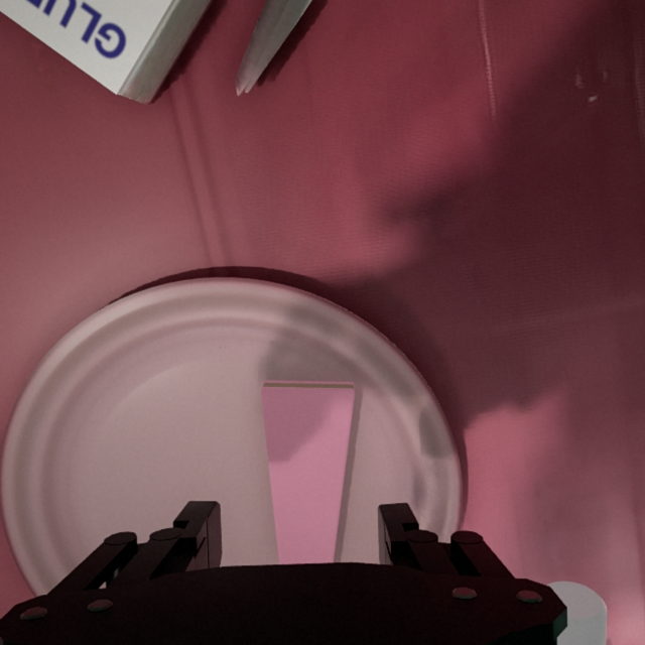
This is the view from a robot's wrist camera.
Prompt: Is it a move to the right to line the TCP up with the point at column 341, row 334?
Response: yes

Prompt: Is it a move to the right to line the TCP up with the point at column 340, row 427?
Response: yes

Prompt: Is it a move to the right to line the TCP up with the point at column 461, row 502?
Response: yes

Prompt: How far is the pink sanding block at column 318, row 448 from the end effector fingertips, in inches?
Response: The gap is 1.5in.

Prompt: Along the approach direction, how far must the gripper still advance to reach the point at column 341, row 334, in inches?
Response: Close to 1.2in.

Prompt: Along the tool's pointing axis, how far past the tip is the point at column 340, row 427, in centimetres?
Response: 3.4cm ahead.

